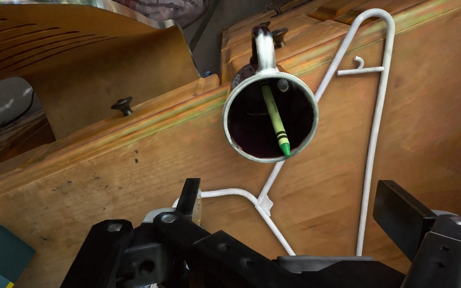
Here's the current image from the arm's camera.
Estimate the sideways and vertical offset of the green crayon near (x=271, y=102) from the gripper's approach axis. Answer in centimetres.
right by 1.1 centimetres / up by 2.4 centimetres
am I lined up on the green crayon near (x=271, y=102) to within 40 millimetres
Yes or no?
yes
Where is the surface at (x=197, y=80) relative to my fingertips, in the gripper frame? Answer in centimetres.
left by 6.7 centimetres / up by 2.8 centimetres / forward by 28.9 centimetres
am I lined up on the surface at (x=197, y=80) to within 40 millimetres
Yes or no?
no
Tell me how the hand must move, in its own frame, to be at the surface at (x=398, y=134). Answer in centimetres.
right by 15.9 centimetres / down by 1.9 centimetres / forward by 17.4 centimetres
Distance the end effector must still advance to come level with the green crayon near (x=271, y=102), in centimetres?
~12.3 centimetres
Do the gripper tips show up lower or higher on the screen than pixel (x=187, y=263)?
higher
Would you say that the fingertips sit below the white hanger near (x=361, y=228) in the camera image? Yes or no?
no
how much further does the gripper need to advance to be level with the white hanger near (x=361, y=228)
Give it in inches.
~7.4 inches
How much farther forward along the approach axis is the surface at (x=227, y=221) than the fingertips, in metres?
~0.194 metres
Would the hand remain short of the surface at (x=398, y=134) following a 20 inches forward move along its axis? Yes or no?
no
